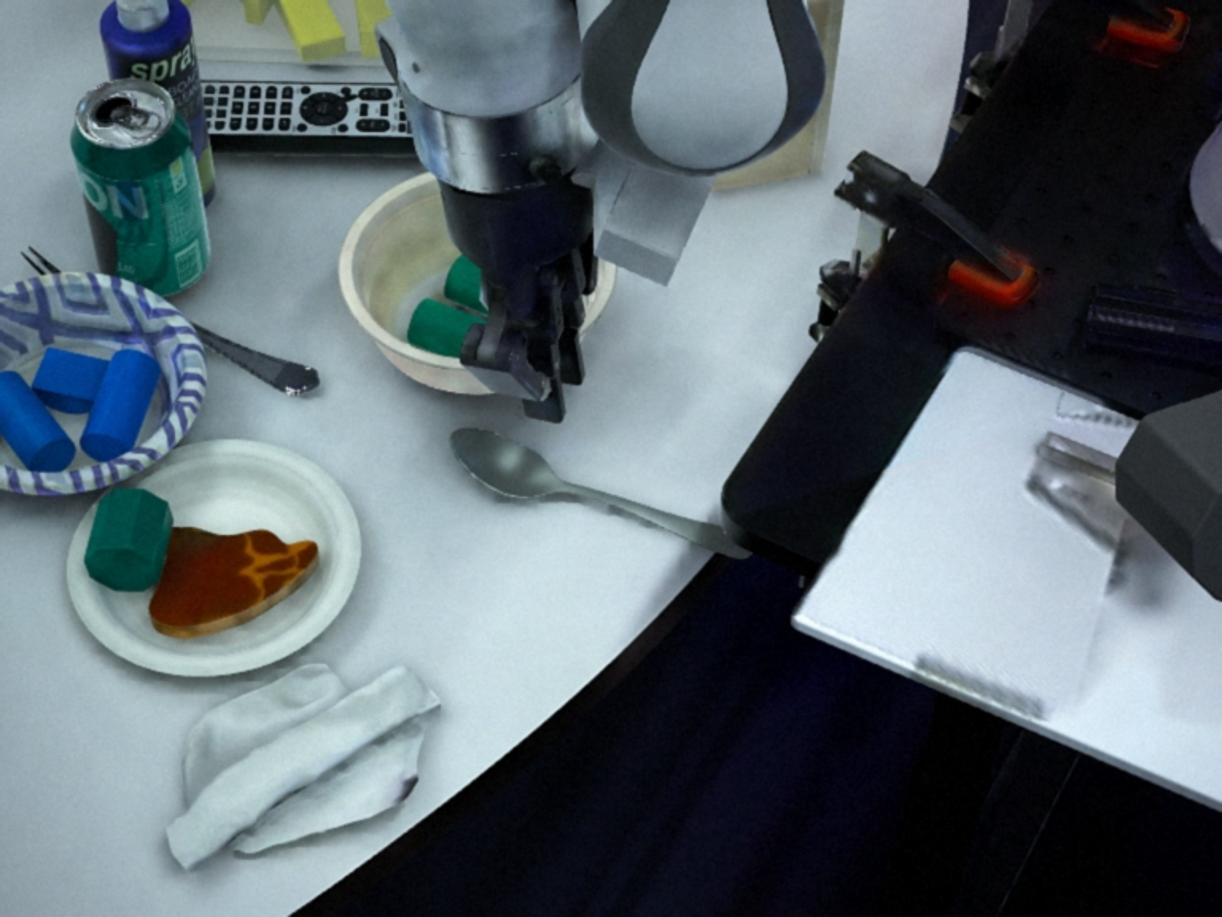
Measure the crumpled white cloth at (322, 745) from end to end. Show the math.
Physical size ~ 12.9 cm
Edge pixels: (184, 788), (432, 712)
Apparent size = sqrt((432 - 184)**2 + (788 - 712)**2) = 259 px
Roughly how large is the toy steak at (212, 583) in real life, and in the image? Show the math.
Physical size ~ 7.4 cm
Edge pixels: (159, 582), (302, 585)
Apparent size = sqrt((302 - 159)**2 + (585 - 582)**2) = 143 px
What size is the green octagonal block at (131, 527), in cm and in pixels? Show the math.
Physical size ~ 5.5 cm
Edge pixels: (116, 590), (141, 488)
Apparent size = sqrt((141 - 116)**2 + (590 - 488)**2) = 105 px
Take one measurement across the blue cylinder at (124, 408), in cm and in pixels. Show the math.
Physical size ~ 2.7 cm
Edge pixels: (97, 397), (144, 416)
Apparent size = sqrt((144 - 97)**2 + (416 - 397)**2) = 51 px
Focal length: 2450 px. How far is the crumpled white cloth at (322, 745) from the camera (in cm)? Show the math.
Depth = focal length * physical size / apparent size = 2450 * 12.9 / 259 = 122.0 cm
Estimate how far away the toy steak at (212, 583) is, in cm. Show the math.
Depth = focal length * physical size / apparent size = 2450 * 7.4 / 143 = 126.8 cm
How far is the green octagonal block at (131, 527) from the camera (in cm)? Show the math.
Depth = focal length * physical size / apparent size = 2450 * 5.5 / 105 = 128.3 cm
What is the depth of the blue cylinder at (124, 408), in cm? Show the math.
Depth = focal length * physical size / apparent size = 2450 * 2.7 / 51 = 129.7 cm
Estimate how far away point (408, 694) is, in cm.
123.4
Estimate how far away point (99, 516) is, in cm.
127.8
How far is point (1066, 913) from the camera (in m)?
2.024
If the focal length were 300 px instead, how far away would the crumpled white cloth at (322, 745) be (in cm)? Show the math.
Depth = focal length * physical size / apparent size = 300 * 12.9 / 259 = 14.9 cm
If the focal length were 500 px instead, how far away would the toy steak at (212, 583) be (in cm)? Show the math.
Depth = focal length * physical size / apparent size = 500 * 7.4 / 143 = 25.9 cm
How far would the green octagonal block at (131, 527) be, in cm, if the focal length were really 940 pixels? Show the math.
Depth = focal length * physical size / apparent size = 940 * 5.5 / 105 = 49.2 cm
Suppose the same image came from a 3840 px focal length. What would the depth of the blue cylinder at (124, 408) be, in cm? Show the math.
Depth = focal length * physical size / apparent size = 3840 * 2.7 / 51 = 203.3 cm
